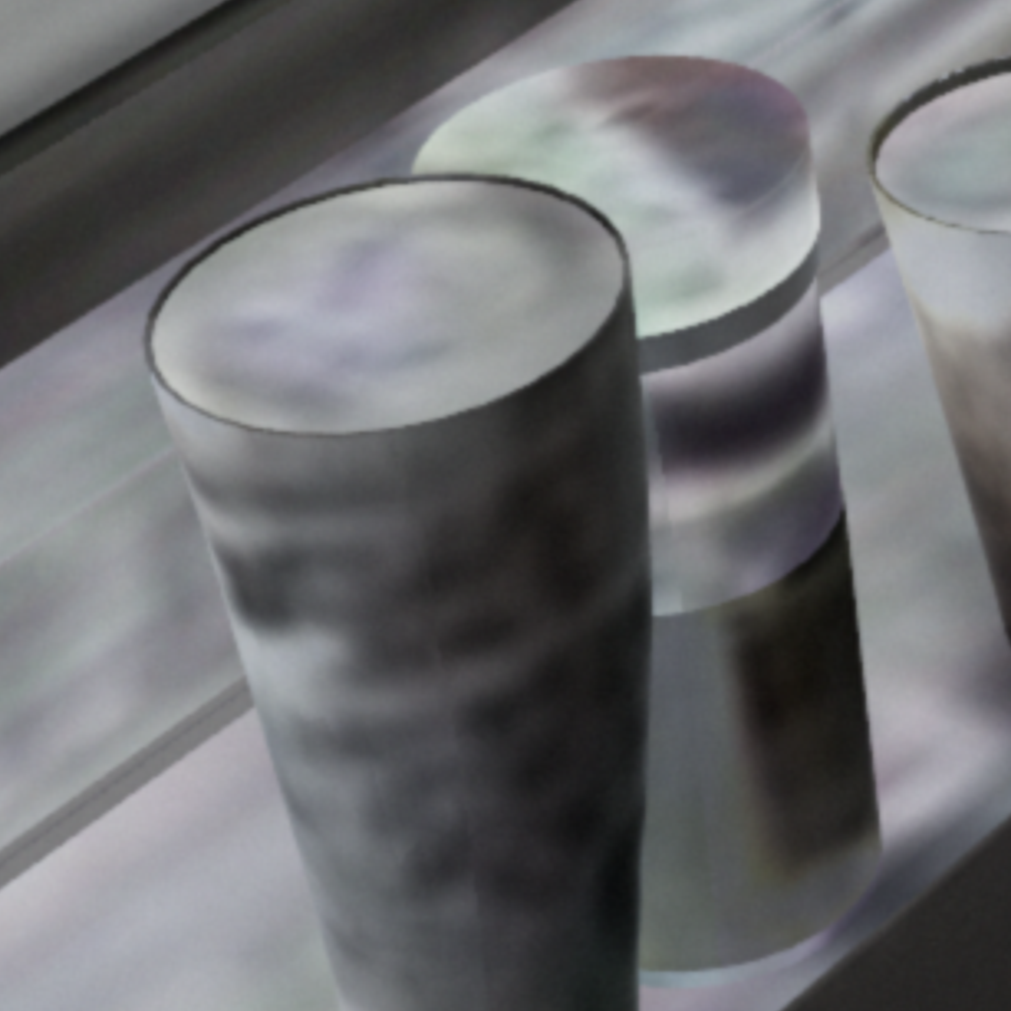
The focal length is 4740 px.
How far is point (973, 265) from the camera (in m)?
0.827
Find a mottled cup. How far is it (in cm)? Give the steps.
Location: (380, 393)
Endpoints: (247, 679), (651, 643)
Size in pixels = sqrt((651 - 247)^2 + (679 - 643)^2) = 406 px
True size: about 6.2 cm
Distance = focal length * true size / size in pixels = 4740 * 6.2 / 406 = 72.4 cm
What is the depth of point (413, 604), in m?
0.695
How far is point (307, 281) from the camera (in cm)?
71.4
